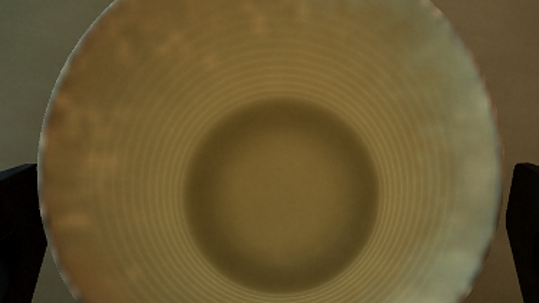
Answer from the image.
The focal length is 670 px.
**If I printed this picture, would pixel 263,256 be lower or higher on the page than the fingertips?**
lower

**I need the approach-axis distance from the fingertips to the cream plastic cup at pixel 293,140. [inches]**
2.4 inches

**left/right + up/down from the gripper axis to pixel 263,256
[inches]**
0.2 inches left and 2.0 inches down

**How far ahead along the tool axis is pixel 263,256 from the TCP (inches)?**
1.6 inches

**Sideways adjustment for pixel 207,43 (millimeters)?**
16 millimeters left

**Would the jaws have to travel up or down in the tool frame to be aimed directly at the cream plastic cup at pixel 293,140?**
down

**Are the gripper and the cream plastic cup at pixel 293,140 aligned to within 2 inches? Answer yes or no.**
yes

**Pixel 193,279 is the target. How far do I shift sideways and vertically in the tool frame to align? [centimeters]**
2.1 centimeters left and 3.3 centimeters down

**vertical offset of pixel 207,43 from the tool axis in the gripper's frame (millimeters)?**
19 millimeters up

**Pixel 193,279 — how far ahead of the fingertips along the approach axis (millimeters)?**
13 millimeters

